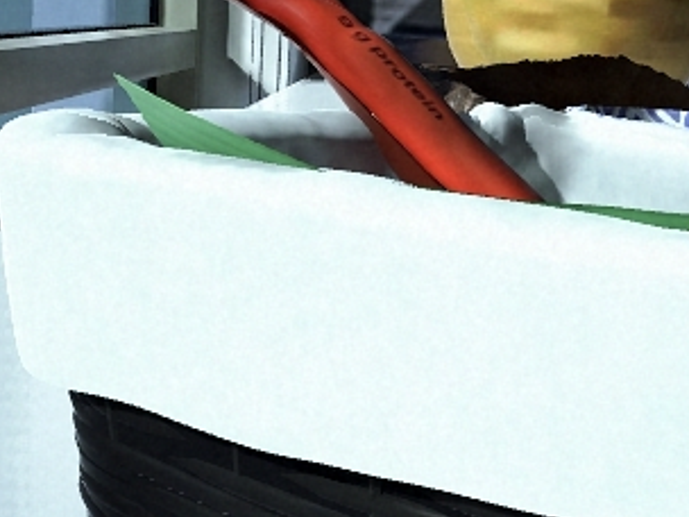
**I want to know how far the point at (506, 368) is from the camera. Reply in plain English.**
The image puts the point at (506, 368) at a depth of 6.7 inches.

**From where the camera stands, is the green packet seen at (223, 141) or the red stick packet seen at (411, 139) closer? Reply in plain English.**
Measured from the camera, the closer of the green packet seen at (223, 141) and the red stick packet seen at (411, 139) is the green packet.

**Work out which of the point at (214, 386) and the point at (533, 180) is closer to the camera. Reply in plain English.**
Checking the point at (214, 386) against the point at (533, 180), the one with less depth is the point at (214, 386).

